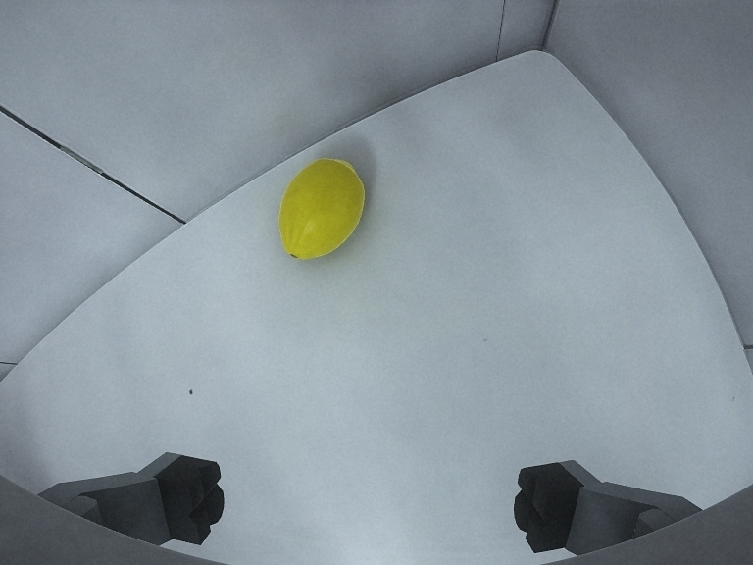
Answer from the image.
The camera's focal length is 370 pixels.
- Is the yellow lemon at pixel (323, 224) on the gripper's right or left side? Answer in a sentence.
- To center on the yellow lemon at pixel (323, 224), the arm must translate left.
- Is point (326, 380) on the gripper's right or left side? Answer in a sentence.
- To center on point (326, 380), the arm must translate left.
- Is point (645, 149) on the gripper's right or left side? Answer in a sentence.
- To center on point (645, 149), the arm must translate right.
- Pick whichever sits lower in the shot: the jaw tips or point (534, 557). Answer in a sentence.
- In the shot, point (534, 557) appears lower than the jaw tips.
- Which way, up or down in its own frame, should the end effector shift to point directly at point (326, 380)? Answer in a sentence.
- In the gripper's frame, pointing straight at point (326, 380) requires the gripper to move down.
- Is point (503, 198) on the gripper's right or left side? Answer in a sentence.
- To center on point (503, 198), the arm must translate right.
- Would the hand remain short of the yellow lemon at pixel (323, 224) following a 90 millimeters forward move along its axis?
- yes
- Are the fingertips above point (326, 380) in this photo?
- No.
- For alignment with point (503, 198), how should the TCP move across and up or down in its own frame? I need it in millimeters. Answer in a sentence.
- To center point (503, 198) on the tool axis, the gripper moves 113 millimeters right and 136 millimeters up.
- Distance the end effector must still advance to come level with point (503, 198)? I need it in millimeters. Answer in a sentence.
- The gripper's remaining advance to be level with point (503, 198) is 217 millimeters.
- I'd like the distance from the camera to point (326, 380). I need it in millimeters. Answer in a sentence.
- Point (326, 380) has a depth from the camera of 293 millimeters.
